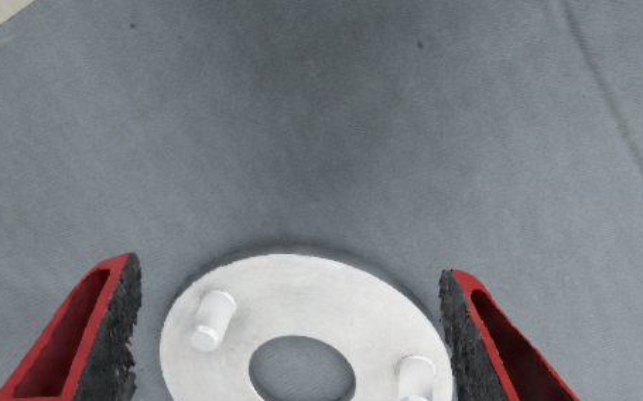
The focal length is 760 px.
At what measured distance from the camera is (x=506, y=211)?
305 millimetres

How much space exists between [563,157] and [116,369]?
0.650ft

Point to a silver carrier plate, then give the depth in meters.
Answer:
[225, 400], 0.368 meters

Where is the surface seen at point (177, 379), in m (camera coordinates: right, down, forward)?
(-0.070, 0.087, 0.366)

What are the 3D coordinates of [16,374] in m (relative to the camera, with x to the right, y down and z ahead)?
(-0.052, 0.030, 0.126)

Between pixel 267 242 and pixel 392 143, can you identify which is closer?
pixel 392 143

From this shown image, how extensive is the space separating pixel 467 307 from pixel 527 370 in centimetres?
1.8

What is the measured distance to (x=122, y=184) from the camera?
325 millimetres

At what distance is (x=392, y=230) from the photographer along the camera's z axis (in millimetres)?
317

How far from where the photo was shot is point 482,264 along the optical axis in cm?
31.9

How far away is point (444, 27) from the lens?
27.3 cm

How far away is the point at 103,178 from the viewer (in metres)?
0.324

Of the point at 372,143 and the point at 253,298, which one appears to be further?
the point at 253,298

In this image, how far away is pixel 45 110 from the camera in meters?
0.312

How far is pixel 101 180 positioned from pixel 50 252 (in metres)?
0.051

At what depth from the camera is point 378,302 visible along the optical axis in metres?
0.326

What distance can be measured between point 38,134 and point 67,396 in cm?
22.2
